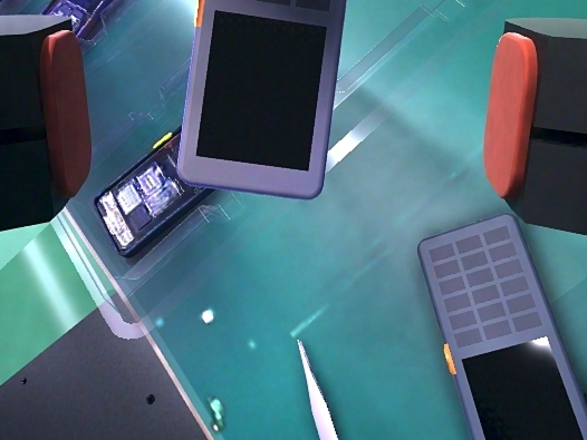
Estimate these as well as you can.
Prompt: Looking at this photo, is point (538, 216) farther from the camera than point (554, 392)?
1: No
2: Yes
Response: 1

Prompt: Which sits closer to the camera, point (198, 81) or point (354, 312), in this frame?
1: point (354, 312)
2: point (198, 81)
Response: 2

Prompt: Compare the depth of point (335, 272) and point (297, 160). Which is farther?
1: point (335, 272)
2: point (297, 160)
Response: 1

Prompt: what depth is point (423, 233) at
1: 7 inches
2: 14 inches
Response: 2

Prompt: What's the length of the vector from point (297, 160) to point (354, 312)?
1: 12 inches
2: 3 inches
3: 6 inches
4: 24 inches
Response: 3

